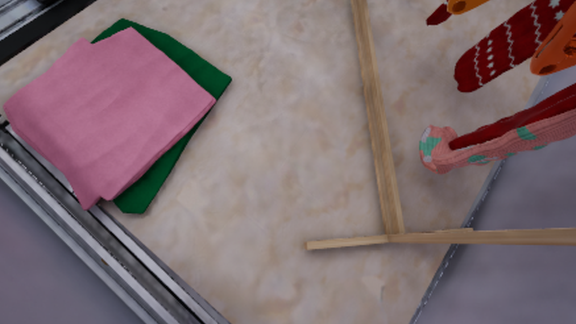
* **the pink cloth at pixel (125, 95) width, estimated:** 22.0 cm
